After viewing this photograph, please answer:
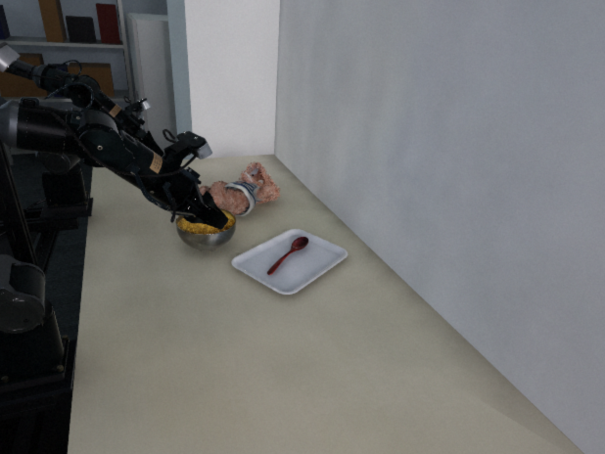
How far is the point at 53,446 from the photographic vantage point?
1.112m

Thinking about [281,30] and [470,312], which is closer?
[470,312]

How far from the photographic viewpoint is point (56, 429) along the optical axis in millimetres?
1158

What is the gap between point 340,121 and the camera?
1.155 metres

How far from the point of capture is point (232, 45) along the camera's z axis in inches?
58.16

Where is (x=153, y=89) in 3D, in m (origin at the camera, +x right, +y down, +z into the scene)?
(-0.864, -0.796, 2.328)

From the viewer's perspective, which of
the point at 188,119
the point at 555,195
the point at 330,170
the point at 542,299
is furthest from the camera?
the point at 188,119

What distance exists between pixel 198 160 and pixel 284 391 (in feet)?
3.755

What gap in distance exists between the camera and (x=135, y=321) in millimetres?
786

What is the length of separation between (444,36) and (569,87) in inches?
10.80

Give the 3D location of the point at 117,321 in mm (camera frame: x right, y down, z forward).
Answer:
(-360, 184, 782)

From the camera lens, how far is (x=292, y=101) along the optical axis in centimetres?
146.3

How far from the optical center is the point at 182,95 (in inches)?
66.57

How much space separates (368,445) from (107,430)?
38.4cm

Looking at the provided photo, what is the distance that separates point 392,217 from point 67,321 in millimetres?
1589

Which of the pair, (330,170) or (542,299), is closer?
(542,299)

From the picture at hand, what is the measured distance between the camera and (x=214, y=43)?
1451 mm

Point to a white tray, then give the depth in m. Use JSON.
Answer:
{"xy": [262, 256], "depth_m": 1.015}
